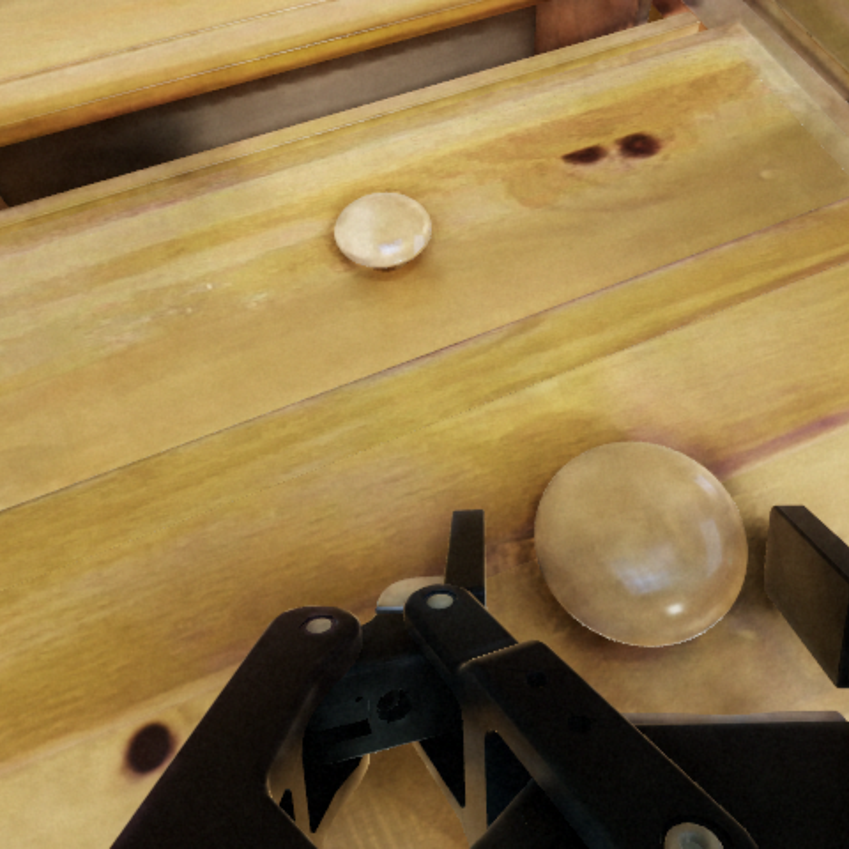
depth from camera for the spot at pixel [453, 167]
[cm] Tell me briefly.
37.8cm.
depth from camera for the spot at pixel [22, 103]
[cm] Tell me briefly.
36.7cm.
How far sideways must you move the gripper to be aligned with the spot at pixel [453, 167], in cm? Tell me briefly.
Just about 4.8cm left.
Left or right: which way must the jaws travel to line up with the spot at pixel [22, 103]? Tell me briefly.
That's left.
